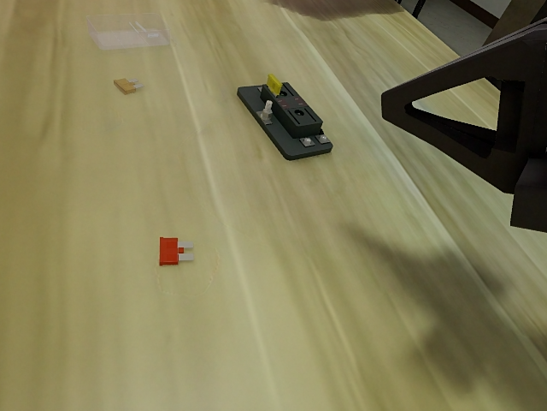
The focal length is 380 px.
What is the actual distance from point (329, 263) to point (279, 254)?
0.110ft

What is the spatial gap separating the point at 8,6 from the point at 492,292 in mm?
493

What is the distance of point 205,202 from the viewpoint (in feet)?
0.835

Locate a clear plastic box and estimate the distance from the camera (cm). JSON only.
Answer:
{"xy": [129, 27], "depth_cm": 38.5}

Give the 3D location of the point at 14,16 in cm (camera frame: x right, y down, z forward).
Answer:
(-24.5, -17.9, 35.6)

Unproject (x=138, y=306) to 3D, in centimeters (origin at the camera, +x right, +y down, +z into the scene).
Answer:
(-7.1, 5.3, 19.7)

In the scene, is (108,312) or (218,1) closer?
(108,312)

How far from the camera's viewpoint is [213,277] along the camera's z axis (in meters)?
0.218

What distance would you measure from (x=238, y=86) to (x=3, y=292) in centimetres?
25.6

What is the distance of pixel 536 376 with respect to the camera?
222mm

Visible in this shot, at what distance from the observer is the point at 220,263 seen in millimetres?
225

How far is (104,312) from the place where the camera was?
0.625 feet

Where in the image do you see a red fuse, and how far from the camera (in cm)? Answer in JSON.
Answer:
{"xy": [166, 252], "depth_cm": 21.7}

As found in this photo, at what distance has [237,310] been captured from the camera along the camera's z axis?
0.680 ft

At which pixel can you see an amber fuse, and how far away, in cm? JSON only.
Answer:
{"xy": [128, 85], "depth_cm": 31.7}

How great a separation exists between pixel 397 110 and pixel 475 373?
0.508ft

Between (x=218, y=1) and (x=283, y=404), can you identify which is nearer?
(x=283, y=404)

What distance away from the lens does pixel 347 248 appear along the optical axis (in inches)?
10.04

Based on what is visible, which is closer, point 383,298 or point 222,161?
point 383,298

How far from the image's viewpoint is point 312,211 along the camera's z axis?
10.69 inches
